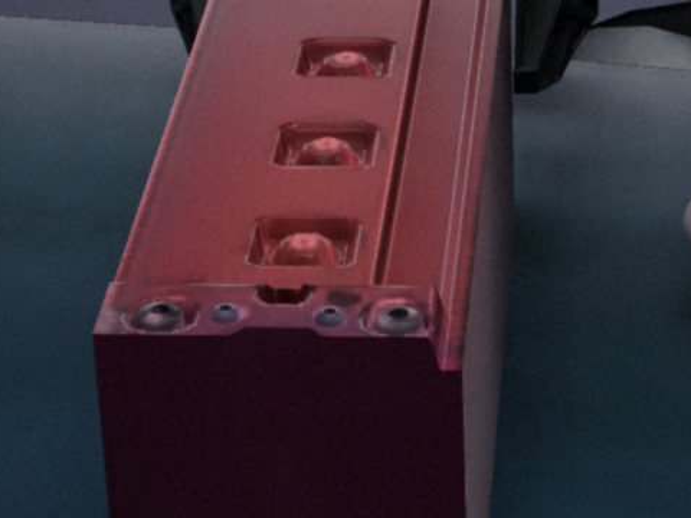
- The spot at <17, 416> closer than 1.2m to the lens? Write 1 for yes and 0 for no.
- 1
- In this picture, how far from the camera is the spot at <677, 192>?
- 0.626m.
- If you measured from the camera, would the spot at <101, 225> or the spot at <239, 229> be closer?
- The spot at <239, 229>.
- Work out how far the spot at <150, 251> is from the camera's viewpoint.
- 0.463m.
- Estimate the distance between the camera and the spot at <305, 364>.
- 0.438m.
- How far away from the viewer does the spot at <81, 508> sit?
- 0.524m.
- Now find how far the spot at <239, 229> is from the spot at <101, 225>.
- 0.159m.
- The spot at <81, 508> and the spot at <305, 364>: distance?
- 0.100m.
